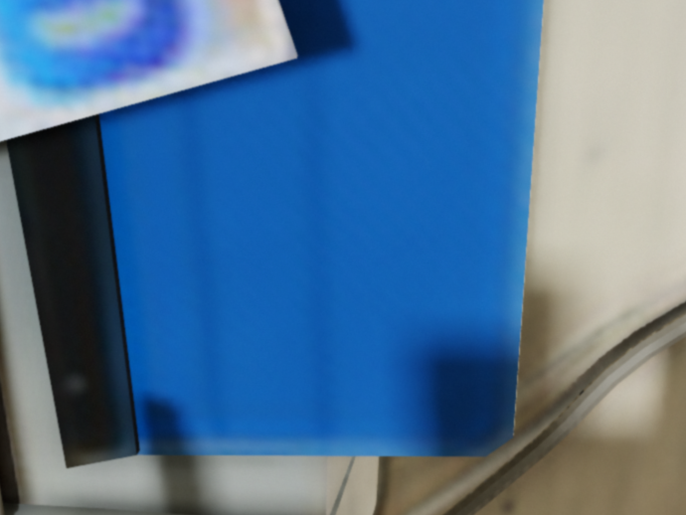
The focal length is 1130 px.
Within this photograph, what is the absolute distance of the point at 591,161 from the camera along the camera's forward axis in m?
0.246

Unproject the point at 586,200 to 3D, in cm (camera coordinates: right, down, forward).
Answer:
(5.4, -1.3, 25.0)

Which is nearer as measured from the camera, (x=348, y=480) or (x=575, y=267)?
(x=348, y=480)

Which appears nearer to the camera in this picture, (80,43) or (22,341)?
(80,43)

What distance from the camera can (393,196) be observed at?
182mm

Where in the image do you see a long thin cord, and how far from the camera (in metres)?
[659,340], 0.248 metres

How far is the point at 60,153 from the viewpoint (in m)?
0.183

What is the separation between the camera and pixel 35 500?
0.726 ft

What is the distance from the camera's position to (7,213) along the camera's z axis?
0.637 ft

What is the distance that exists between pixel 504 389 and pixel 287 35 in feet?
0.300

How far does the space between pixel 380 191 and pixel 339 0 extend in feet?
0.100

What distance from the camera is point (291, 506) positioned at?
0.217m

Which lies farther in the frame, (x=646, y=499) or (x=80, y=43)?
(x=646, y=499)

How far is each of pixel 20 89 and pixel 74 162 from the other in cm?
5.2

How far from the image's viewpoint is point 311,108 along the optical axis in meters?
0.177

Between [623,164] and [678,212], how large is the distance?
0.057 feet

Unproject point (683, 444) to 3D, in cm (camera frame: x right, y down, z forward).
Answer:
(8.5, 4.7, 27.6)

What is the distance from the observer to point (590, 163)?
0.806 ft
